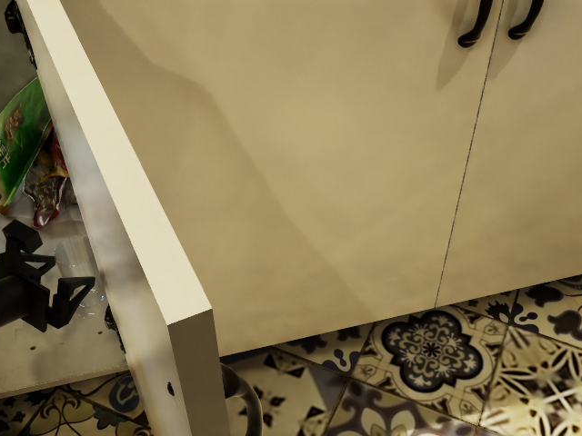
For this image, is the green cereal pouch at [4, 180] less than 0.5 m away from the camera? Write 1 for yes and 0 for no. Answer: 0
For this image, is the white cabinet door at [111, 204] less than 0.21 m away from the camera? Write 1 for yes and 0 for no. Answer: 0
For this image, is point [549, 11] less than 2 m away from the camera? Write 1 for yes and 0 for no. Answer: 1
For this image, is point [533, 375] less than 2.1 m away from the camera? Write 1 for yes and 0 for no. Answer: 1
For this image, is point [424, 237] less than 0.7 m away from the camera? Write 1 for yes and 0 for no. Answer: 0
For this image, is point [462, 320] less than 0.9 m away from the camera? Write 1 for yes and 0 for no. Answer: 0
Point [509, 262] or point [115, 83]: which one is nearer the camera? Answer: Point [115, 83]
